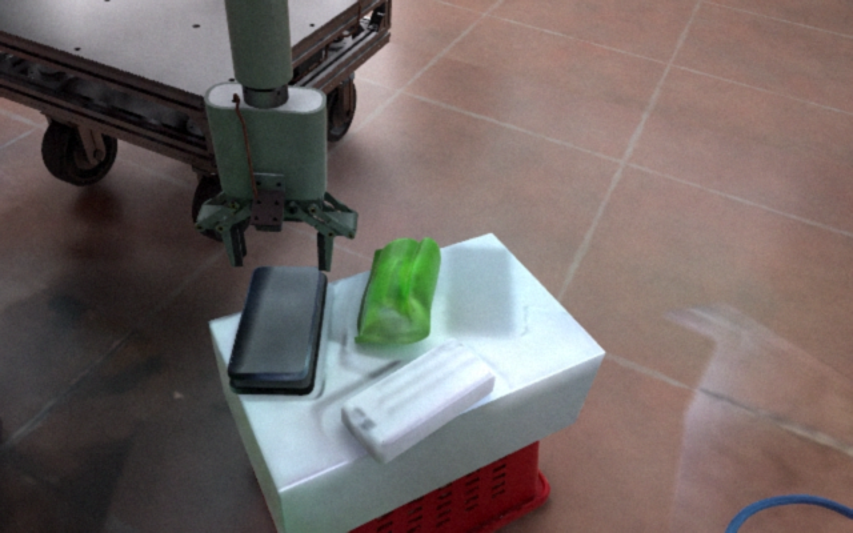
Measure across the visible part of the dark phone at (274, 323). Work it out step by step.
True span ~ 7.6 cm
Edge pixels: (240, 318), (314, 329)
Span in the image = sqrt((314 - 240)**2 + (329 - 318)**2) = 75 px
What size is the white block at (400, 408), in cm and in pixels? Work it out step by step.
True span ~ 13.7 cm
Edge pixels: (355, 439), (477, 358)
Span in the image = sqrt((477 - 355)**2 + (439 - 358)**2) = 146 px
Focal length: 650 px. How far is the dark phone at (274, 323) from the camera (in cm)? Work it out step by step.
Depth = focal length * true span / span in the image = 650 * 7.6 / 75 = 65.9 cm
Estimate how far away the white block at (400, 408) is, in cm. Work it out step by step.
Depth = focal length * true span / span in the image = 650 * 13.7 / 146 = 61.0 cm
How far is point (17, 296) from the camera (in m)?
1.11
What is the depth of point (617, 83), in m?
1.85
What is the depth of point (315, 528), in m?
0.61
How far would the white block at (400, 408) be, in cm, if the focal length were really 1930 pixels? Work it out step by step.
Depth = focal length * true span / span in the image = 1930 * 13.7 / 146 = 181.1 cm
